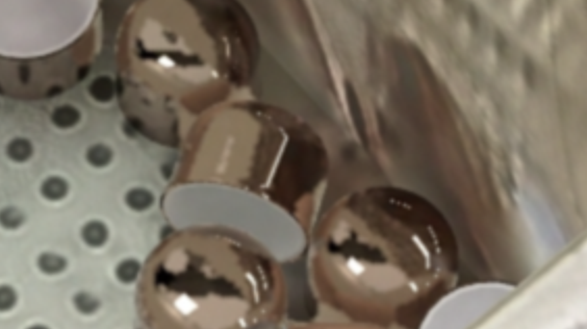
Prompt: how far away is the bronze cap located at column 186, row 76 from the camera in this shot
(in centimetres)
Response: 81.5

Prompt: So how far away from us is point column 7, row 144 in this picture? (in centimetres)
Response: 84.4

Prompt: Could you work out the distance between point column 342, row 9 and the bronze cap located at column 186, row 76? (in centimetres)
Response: 6.4

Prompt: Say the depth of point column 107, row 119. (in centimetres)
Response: 85.0

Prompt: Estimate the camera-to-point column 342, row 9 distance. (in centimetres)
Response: 79.3

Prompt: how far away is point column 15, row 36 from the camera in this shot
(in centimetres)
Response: 86.2

